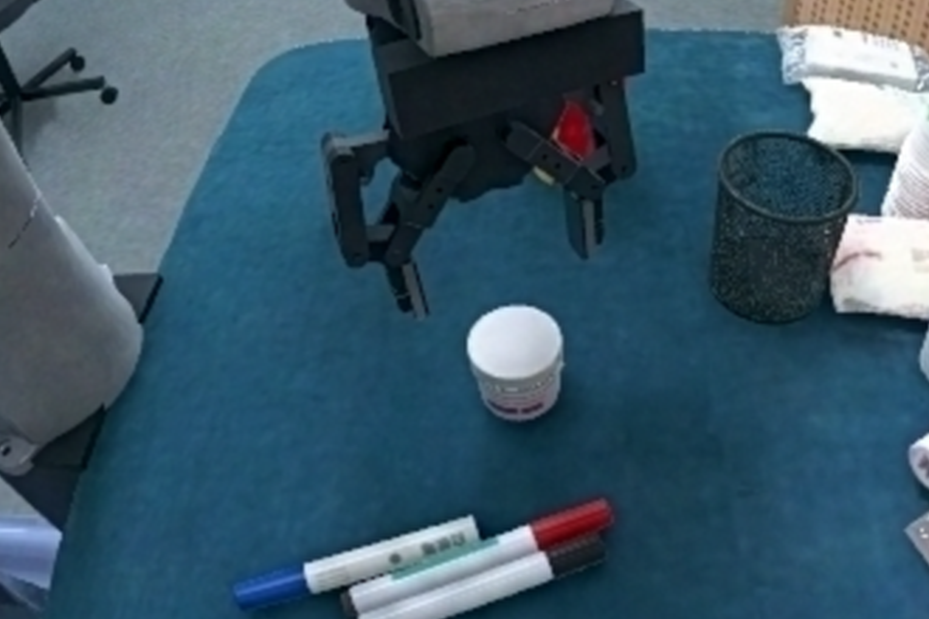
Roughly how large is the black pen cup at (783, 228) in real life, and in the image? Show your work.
Real span: about 12.9 cm
Opposite edges: (774, 326), (793, 132)
Span in pixels = sqrt((793 - 774)^2 + (326 - 132)^2) = 195 px
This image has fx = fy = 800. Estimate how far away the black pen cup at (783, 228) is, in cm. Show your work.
Distance from the camera = focal length * real span / span in pixels = 800 * 12.9 / 195 = 52.9 cm
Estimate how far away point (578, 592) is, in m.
0.42
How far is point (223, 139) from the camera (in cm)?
66.2
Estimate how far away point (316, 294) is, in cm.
54.5
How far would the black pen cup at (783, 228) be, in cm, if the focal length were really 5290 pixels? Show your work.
Distance from the camera = focal length * real span / span in pixels = 5290 * 12.9 / 195 = 350.0 cm
